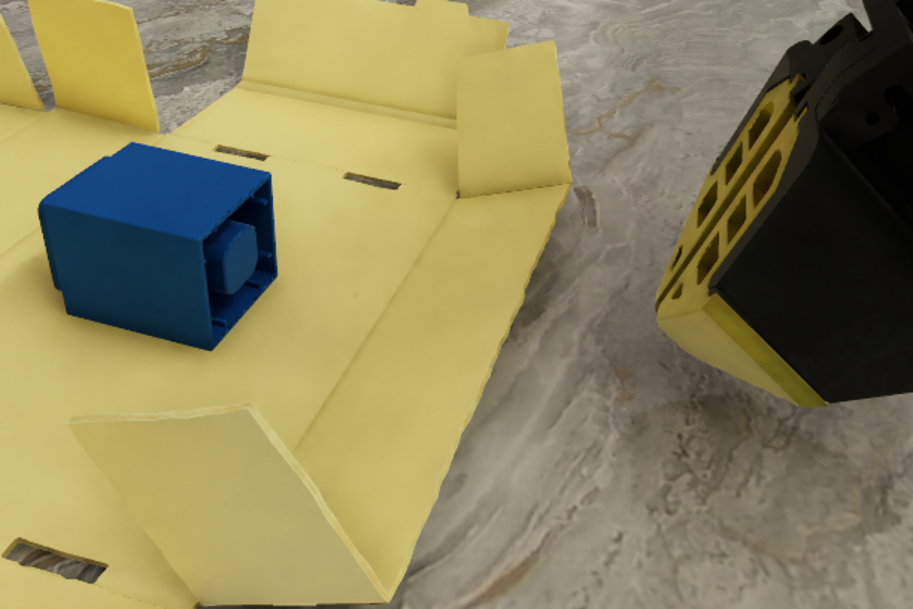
- breadth of the small blue block at (129,223): 2.2 inches
